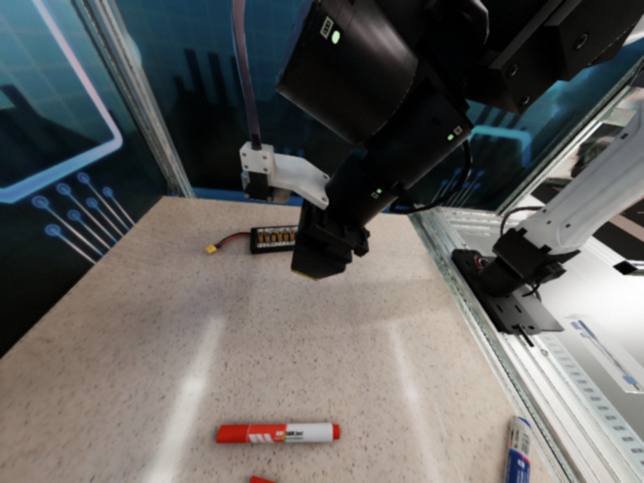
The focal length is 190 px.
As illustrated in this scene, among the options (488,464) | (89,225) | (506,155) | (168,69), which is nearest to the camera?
(488,464)

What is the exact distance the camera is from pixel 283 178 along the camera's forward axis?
6.12 inches

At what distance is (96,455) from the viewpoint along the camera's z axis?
7.91 inches

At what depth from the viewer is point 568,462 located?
0.25 m

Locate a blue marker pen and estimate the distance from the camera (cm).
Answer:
(516, 468), 22.0 cm

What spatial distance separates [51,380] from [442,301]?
1.991ft

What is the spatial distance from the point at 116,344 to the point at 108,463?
132mm

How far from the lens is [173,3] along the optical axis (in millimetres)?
325

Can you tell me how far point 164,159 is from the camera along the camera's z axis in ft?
1.55

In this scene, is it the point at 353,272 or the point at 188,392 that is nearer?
the point at 188,392

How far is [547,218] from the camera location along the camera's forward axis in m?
0.27

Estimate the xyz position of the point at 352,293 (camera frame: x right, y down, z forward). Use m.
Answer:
(0.061, 0.104, 0.372)

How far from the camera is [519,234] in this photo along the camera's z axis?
310 millimetres

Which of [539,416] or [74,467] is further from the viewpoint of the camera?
[539,416]

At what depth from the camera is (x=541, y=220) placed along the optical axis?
281mm

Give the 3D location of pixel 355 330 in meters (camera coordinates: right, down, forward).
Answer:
(0.058, 0.154, 0.324)

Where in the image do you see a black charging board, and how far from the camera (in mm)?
[277,238], 439 mm

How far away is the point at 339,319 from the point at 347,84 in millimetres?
325

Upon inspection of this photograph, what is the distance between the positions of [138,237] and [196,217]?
0.12m
